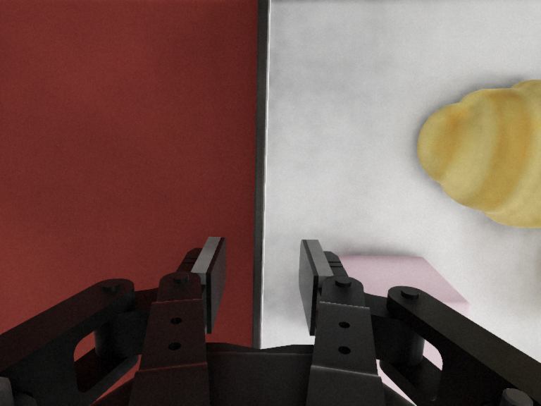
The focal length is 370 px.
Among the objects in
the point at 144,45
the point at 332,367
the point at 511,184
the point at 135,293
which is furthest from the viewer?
the point at 144,45

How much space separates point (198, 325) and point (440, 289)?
12.6 cm

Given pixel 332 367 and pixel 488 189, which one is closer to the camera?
pixel 332 367

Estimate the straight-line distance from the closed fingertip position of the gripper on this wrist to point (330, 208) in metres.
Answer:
0.060

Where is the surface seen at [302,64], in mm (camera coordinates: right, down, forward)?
(15, -65, 175)

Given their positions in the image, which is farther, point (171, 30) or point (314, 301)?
point (171, 30)

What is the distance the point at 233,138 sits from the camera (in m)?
0.188

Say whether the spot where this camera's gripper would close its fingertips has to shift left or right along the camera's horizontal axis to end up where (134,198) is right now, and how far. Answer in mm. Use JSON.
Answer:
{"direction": "left", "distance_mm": 68}

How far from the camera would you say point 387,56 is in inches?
6.88

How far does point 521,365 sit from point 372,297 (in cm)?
4.3

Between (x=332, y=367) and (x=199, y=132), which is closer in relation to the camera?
(x=332, y=367)

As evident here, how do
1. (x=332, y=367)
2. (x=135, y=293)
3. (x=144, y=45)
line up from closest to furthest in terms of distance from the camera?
(x=332, y=367), (x=135, y=293), (x=144, y=45)

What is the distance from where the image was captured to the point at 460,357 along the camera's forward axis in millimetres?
84

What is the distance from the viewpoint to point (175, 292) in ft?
0.341

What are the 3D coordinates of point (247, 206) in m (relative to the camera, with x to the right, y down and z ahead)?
(-0.012, 0.002, 0.198)

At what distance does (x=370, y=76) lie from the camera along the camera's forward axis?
17.7 centimetres

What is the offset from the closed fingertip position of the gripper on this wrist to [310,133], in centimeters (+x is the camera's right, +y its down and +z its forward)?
(2.3, -6.0, 3.2)

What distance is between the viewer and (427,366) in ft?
0.350

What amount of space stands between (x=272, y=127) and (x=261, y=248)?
3.01 inches

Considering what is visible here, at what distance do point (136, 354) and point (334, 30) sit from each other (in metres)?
0.154

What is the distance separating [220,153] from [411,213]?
4.11 inches

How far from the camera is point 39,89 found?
0.181m

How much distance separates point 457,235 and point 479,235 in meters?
0.012

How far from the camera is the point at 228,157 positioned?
0.191m

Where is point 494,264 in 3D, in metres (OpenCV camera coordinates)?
(0.123, 0.034, 0.204)

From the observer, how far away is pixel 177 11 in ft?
0.567

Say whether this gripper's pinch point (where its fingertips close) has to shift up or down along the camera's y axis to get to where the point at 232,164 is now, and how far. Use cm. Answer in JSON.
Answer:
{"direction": "up", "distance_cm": 4.5}
